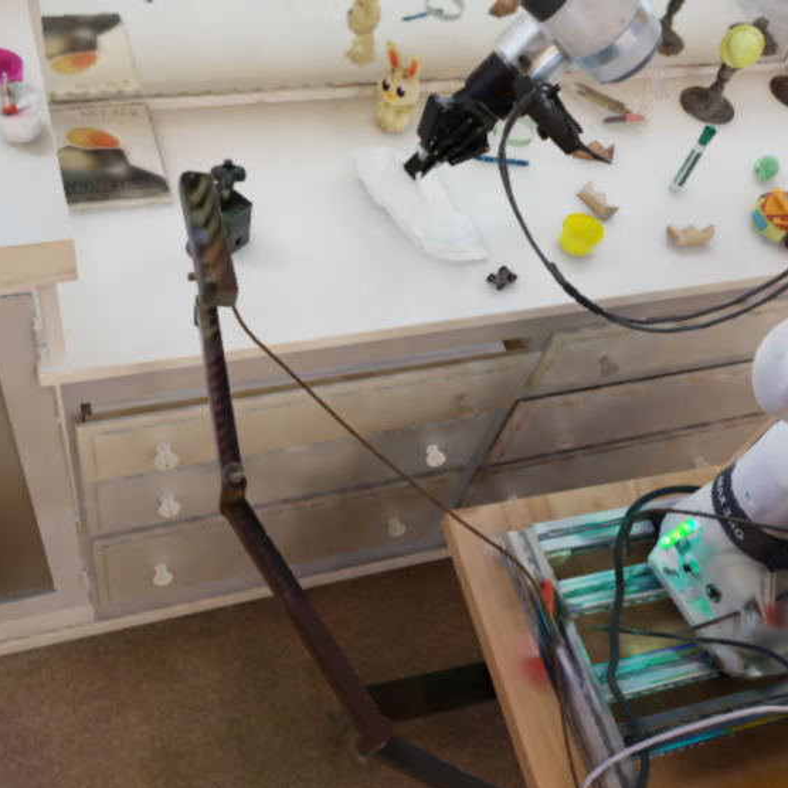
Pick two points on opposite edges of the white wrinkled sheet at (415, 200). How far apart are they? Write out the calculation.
Physical size ≈ 19.1 cm
Opposite edges: (375, 147), (461, 261)
Apparent size = sqrt((461 - 375)^2 + (261 - 147)^2) = 143 px
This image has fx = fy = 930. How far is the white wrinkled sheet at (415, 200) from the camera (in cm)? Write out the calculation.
Distance = focal length * physical size / apparent size = 930 * 19.1 / 143 = 124.2 cm
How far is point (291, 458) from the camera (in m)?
1.430
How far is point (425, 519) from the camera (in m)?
1.799
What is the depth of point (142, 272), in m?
1.180
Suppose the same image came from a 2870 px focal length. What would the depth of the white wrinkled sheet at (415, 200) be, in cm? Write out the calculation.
Distance = focal length * physical size / apparent size = 2870 * 19.1 / 143 = 383.3 cm
